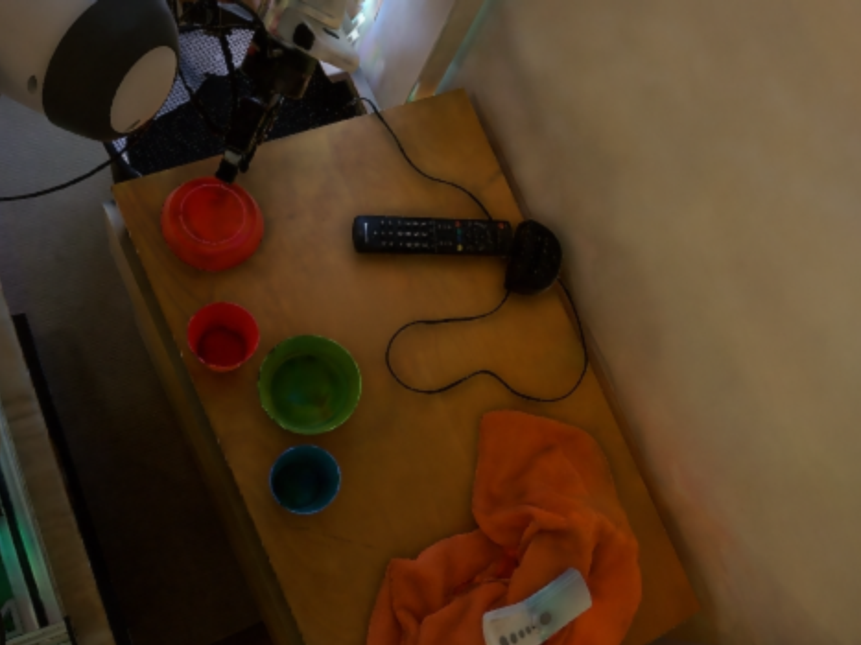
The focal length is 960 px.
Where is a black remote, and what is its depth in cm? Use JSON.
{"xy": [483, 231], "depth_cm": 128.1}
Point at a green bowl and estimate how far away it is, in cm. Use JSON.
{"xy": [319, 376], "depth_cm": 118.1}
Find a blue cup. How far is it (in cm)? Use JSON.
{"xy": [308, 480], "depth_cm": 114.9}
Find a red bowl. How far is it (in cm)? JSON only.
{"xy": [205, 214], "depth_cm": 113.1}
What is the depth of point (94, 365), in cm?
179.3
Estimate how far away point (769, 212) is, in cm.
92.8
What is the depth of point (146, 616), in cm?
173.1
